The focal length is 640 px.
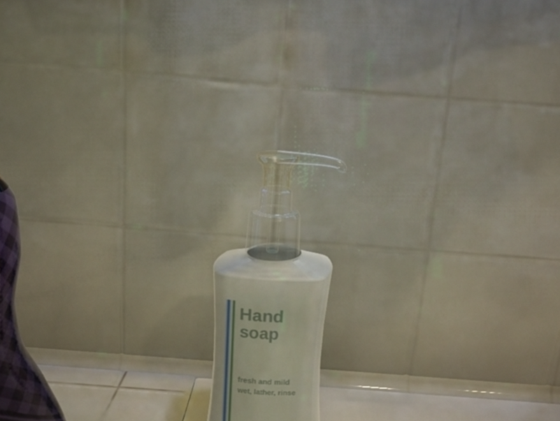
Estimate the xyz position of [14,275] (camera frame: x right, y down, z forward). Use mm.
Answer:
(-91, 22, 223)

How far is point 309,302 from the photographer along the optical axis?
36.8 centimetres

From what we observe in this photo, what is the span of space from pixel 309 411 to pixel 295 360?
37 millimetres

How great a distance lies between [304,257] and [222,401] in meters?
0.101

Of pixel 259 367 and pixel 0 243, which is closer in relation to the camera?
pixel 0 243

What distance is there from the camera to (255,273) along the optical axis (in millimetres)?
367

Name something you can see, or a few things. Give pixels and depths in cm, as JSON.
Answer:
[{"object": "white soap pump bottle", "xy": [271, 376], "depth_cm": 38.2}]

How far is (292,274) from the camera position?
14.42 inches

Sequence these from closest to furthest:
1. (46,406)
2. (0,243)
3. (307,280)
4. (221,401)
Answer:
(0,243) → (46,406) → (307,280) → (221,401)

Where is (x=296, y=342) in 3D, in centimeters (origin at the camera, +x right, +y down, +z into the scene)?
(1.0, 7.7, 37.6)

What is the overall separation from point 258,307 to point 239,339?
0.024m

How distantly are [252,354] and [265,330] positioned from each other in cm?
1.8

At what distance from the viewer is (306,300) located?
0.367 meters

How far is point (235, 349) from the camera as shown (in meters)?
0.380

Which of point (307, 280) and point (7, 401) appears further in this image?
point (307, 280)

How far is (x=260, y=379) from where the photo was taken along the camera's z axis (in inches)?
15.06

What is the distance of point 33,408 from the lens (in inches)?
9.41

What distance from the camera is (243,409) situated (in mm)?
389
